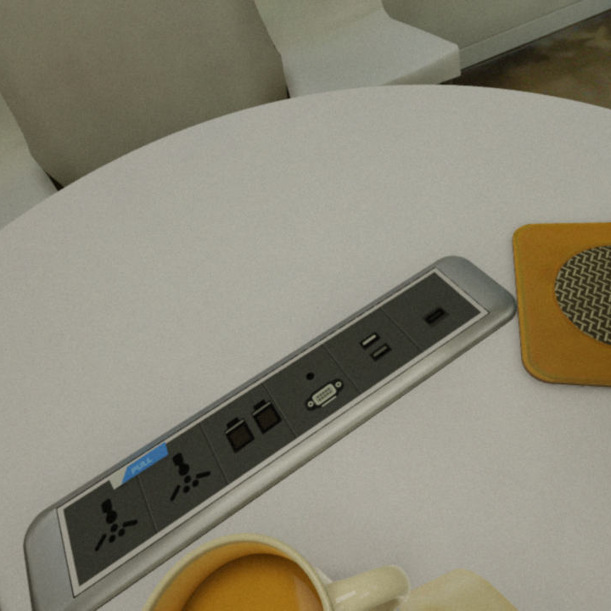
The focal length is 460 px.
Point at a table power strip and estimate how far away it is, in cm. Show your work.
Location: (169, 498)
Endpoints: (28, 588), (482, 271)
Apparent span = sqrt((482 - 28)**2 + (588 - 271)**2) = 554 px
True span ~ 37.9 cm
Depth = focal length * true span / apparent span = 460 * 37.9 / 554 = 31.5 cm
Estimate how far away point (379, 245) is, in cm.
41.7
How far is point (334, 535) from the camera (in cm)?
27.8
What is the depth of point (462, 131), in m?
0.50
